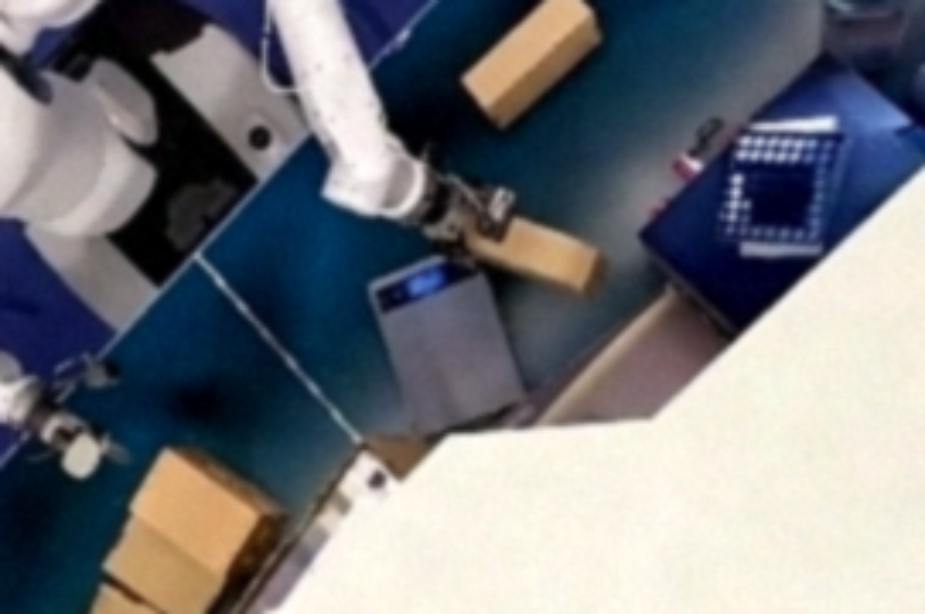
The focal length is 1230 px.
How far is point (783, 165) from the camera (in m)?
1.54
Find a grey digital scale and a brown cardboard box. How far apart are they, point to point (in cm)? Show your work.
Grey digital scale: at (445, 322), depth ≈ 181.7 cm
Brown cardboard box: at (192, 499), depth ≈ 182.0 cm
Offset in the image plane ≈ 45.7 cm
Depth offset = 182.0 - 181.7 = 0.3 cm
Total distance = √(offset in the image plane² + depth offset²) = √(45.7² + 0.3²) = 45.7 cm
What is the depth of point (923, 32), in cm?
165.6
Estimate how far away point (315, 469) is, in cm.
188.9
